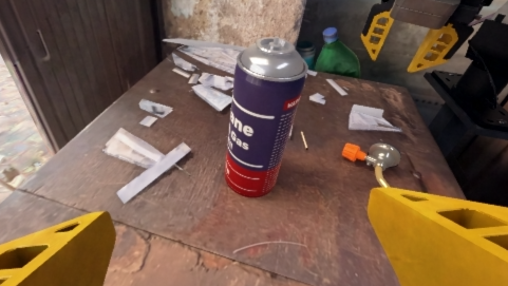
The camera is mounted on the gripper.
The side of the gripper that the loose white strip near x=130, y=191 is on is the left.
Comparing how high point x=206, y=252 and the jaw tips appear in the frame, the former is lower.
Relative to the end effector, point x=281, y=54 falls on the right.
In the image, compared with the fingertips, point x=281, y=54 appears higher.
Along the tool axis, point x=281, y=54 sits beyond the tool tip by 13.0 centimetres.
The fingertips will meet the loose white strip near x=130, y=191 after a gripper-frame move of 11.0 centimetres to the left, 12.7 centimetres down and 15.6 centimetres forward.
